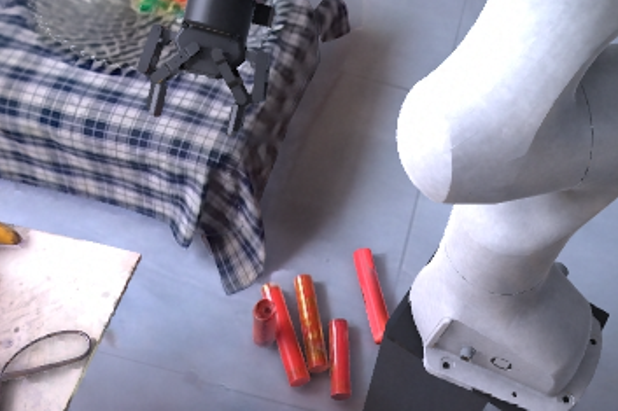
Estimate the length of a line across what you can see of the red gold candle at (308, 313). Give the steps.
Physical span ≈ 18.4 cm
Edges: (301, 274), (319, 372)
Span in pixels = √((319 - 301)² + (372 - 274)²) = 100 px
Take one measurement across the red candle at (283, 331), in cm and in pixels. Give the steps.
Physical span ≈ 19.5 cm
Edges: (268, 283), (301, 384)
Span in pixels = √((301 - 268)² + (384 - 283)²) = 106 px
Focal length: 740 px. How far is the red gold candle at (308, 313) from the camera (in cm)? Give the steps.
Distance from the camera = focal length × physical span / span in pixels = 740 × 18.4 / 100 = 136.2 cm
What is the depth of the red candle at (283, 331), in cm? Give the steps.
Distance from the camera = focal length × physical span / span in pixels = 740 × 19.5 / 106 = 136.1 cm
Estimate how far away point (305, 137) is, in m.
1.634
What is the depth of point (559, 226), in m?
0.631
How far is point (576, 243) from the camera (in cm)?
156.3
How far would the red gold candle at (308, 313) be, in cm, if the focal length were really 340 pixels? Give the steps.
Distance from the camera = focal length × physical span / span in pixels = 340 × 18.4 / 100 = 62.6 cm
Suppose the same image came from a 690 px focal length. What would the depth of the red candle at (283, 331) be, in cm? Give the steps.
Distance from the camera = focal length × physical span / span in pixels = 690 × 19.5 / 106 = 126.9 cm
